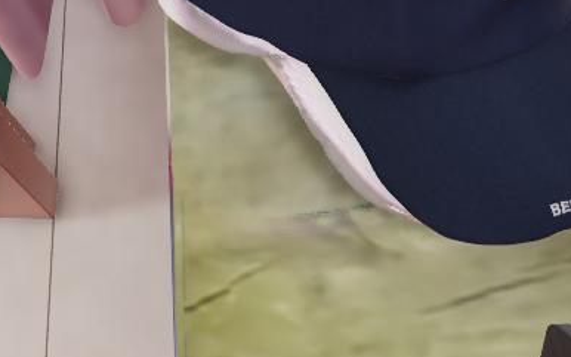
From the viewpoint of this photo, the surface at (459, 326) is 43.4 cm away.
The nearer to the camera, of the surface at (182, 89) and the white cap seen at (305, 99), is the white cap seen at (305, 99).
In this image, the depth of the surface at (533, 137) is roughly 39.2 cm.
Looking through the camera, the surface at (324, 356) is about 43.2 cm away.
Between the surface at (533, 137) and the surface at (324, 356), the distance is 14.1 cm.
The depth of the surface at (333, 82) is 40.1 cm.
The distance from the camera to the surface at (485, 178) is 39.4 cm.
The surface at (363, 320) has a depth from the camera of 43.7 cm.
